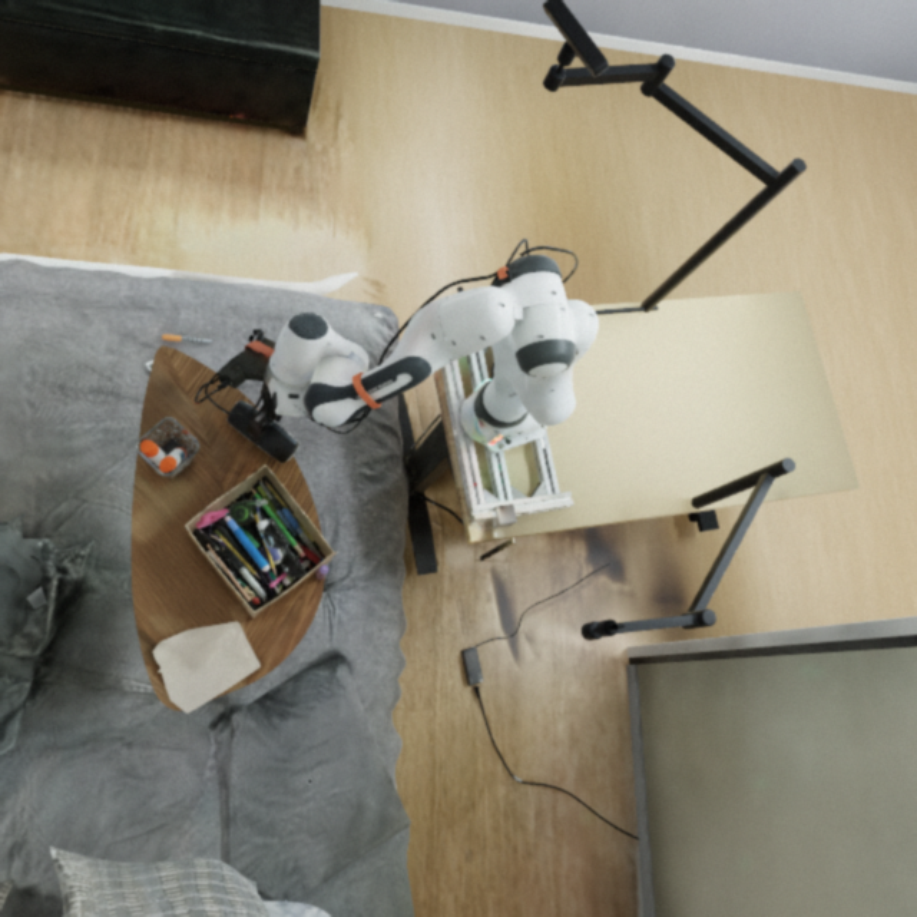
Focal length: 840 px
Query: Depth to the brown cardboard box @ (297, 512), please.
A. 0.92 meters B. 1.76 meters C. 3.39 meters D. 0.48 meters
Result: B
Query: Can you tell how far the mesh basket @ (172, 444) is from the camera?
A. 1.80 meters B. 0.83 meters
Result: A
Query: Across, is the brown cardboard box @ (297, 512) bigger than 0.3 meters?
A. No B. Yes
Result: A
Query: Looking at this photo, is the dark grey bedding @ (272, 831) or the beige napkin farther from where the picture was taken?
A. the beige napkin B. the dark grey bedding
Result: B
